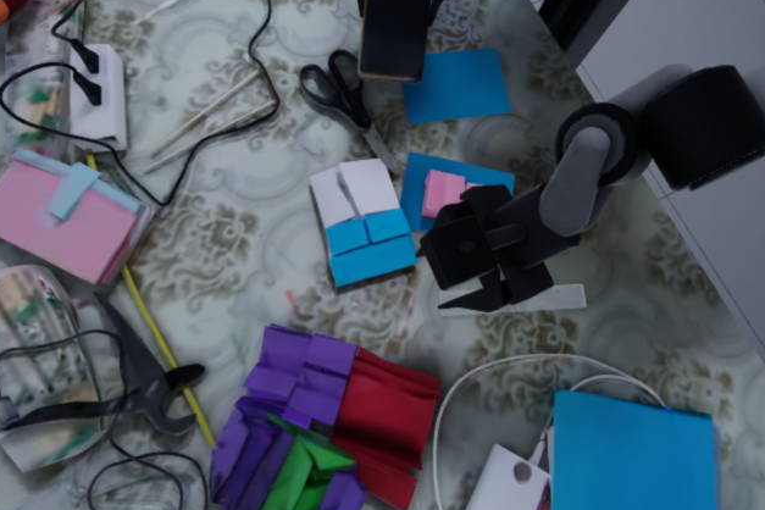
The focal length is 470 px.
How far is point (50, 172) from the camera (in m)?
0.530
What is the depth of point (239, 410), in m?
0.503
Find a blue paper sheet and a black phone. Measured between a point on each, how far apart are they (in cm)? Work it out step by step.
Blue paper sheet: at (475, 93), depth ≈ 66.1 cm
Black phone: at (404, 49), depth ≈ 57.1 cm
Difference across the image ≈ 10.3 cm
Depth difference = 66.1 - 57.1 = 9.0 cm
Straight-line distance = √(difference across the image² + depth difference²) = √(10.3² + 9.0²) = 13.7 cm
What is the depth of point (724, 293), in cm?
144.8
